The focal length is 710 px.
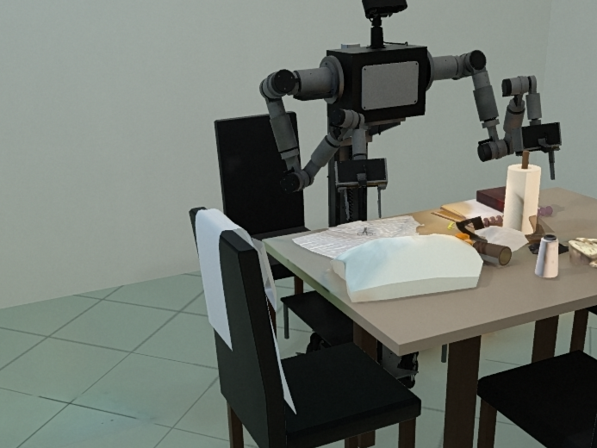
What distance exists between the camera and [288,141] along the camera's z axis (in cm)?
238.6

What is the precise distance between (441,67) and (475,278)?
950 millimetres

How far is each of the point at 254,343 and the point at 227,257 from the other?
0.217 metres

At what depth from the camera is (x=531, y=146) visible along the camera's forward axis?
2.377 meters

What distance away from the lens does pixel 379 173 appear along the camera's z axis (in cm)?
226.2

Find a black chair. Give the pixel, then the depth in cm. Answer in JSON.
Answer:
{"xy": [348, 391], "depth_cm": 202.4}

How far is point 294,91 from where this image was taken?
234.5cm

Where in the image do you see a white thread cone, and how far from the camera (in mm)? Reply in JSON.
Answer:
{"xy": [548, 252], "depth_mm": 1938}

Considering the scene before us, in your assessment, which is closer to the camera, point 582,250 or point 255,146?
point 582,250

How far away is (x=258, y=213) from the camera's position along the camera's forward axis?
3.313 meters

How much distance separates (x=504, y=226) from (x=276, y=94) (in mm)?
831

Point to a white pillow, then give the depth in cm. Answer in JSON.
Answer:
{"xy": [434, 264], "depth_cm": 190.0}

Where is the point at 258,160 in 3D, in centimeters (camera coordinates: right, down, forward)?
(-18.5, -28.8, 326.4)

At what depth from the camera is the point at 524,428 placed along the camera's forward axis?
1.930 meters

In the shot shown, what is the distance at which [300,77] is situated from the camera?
2336mm

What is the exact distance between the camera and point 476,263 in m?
1.952

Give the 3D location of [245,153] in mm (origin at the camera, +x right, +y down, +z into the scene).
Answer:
(-238, -316, 3235)

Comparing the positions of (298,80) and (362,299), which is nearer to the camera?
(362,299)

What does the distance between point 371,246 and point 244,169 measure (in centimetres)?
138.9
